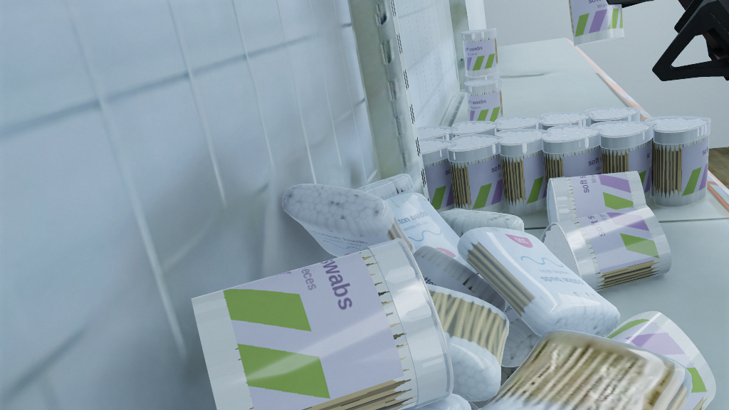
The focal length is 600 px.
Query: need distance the labelled swab pack located at (499,250) to point (421,240)
Measure in cm.
Result: 8.3 centimetres
Query: What depth would a depth sensor at the camera report for the labelled swab pack located at (499,250)? Measure in cm.
Result: 32.3 centimetres
Query: Range to point (514,386)? Measure in cm.
Result: 24.9 centimetres
Query: quick check: point (421,240) or point (630,119) closer to cam?
Result: Point (421,240)
Query: i need the depth for point (700,398)
Measure in cm.
Result: 29.7 centimetres
Query: What depth does the camera see point (346,329) at? Measure in cm.
Result: 19.3 centimetres
